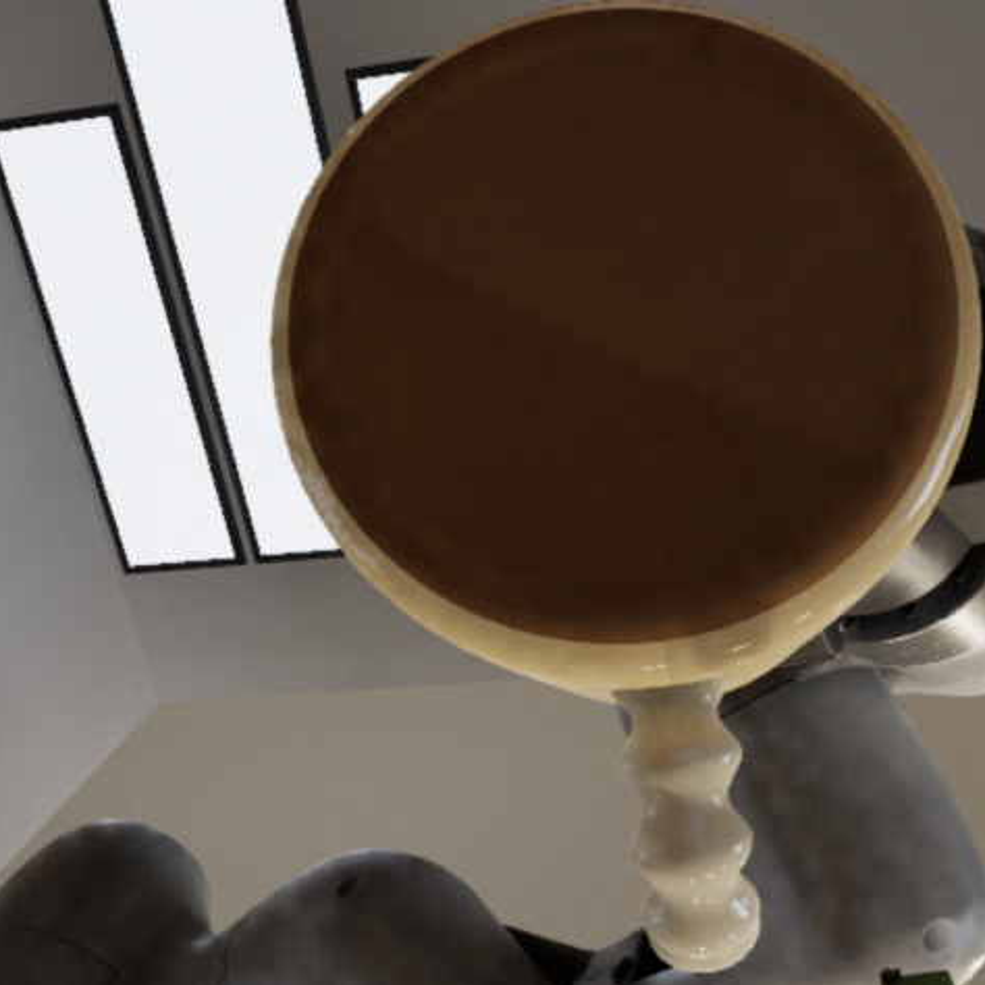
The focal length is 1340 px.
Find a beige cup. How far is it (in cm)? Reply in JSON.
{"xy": [663, 458], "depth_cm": 16.4}
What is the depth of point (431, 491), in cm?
16.4
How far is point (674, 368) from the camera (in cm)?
16.6
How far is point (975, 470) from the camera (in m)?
0.32
